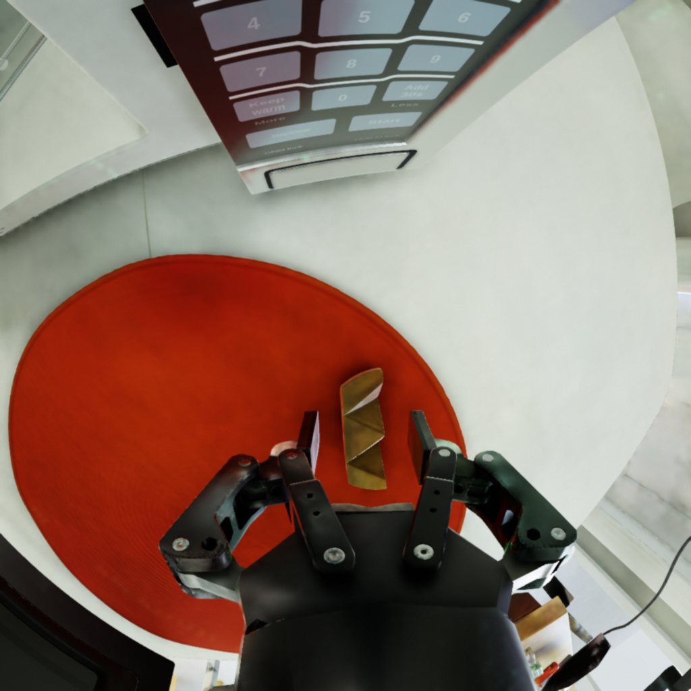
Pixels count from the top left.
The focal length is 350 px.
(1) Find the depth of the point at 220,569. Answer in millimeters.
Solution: 89 millimeters
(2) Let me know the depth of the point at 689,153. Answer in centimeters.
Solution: 33.2 centimeters
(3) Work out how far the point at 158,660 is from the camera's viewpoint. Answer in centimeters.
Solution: 20.0 centimeters
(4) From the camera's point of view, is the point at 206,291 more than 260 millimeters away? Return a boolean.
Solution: false
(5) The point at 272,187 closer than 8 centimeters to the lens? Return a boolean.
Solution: false
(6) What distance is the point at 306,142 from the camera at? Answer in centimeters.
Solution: 11.0 centimeters
